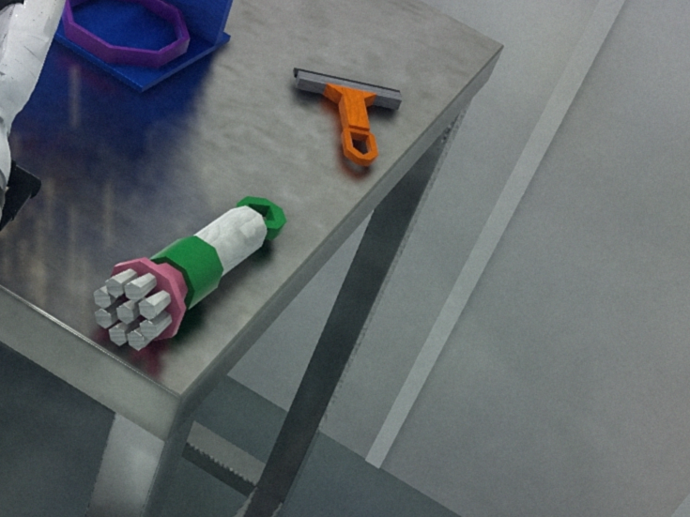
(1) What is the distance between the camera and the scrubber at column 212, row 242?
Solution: 70.1 centimetres
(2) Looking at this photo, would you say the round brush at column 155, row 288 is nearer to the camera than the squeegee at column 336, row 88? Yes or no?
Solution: yes
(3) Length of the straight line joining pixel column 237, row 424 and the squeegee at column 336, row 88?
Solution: 84.8 centimetres
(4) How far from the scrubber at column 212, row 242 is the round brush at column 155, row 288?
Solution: 6.0 centimetres
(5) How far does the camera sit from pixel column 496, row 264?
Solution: 145.2 centimetres
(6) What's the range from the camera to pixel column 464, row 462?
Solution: 162.0 centimetres
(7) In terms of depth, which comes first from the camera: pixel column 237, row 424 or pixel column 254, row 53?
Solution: pixel column 254, row 53
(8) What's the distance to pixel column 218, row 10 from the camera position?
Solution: 88.7 centimetres
